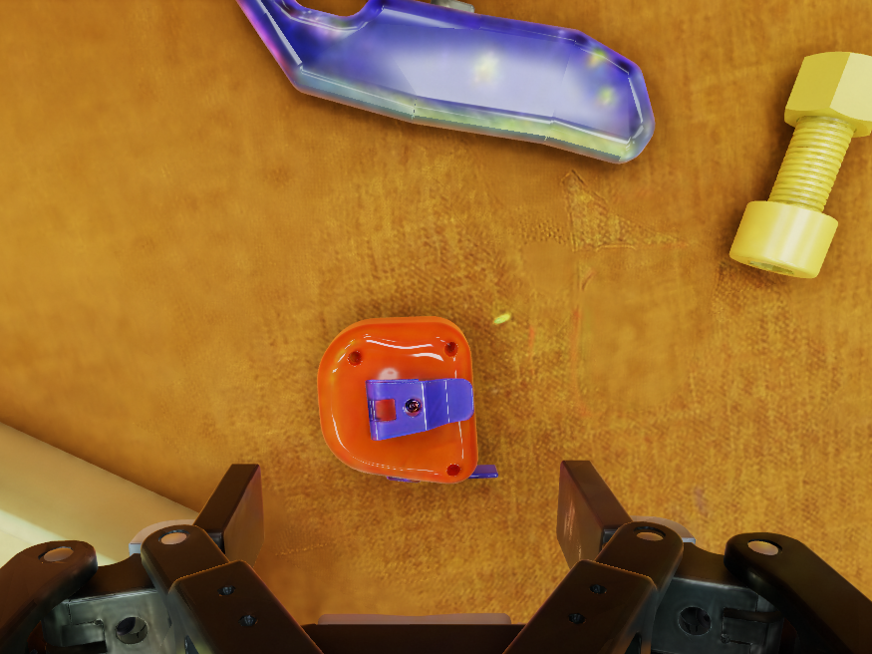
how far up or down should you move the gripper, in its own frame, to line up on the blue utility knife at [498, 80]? 10.8cm up
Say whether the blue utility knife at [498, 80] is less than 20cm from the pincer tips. yes
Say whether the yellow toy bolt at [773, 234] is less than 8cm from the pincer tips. no
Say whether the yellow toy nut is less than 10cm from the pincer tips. no
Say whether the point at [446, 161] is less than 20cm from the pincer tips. yes
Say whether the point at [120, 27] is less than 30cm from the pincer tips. yes
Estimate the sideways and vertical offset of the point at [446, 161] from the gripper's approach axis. 1.2cm right and 8.5cm up
